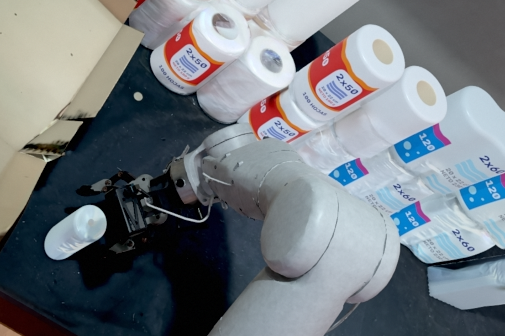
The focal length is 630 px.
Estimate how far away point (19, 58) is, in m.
0.980
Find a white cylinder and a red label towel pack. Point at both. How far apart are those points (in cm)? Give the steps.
White cylinder: at (64, 237), depth ~ 95.7 cm
Red label towel pack: at (373, 69), depth ~ 103.0 cm
Gap across the image ~ 55.5 cm
Depth gap = 103.0 - 95.7 = 7.3 cm
Straight-line distance = sqrt(gap across the image**2 + depth gap**2) = sqrt(55.5**2 + 7.3**2) = 56.0 cm
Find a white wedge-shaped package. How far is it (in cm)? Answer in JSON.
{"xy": [458, 283], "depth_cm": 137.9}
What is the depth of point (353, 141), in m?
1.162
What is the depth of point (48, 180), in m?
1.042
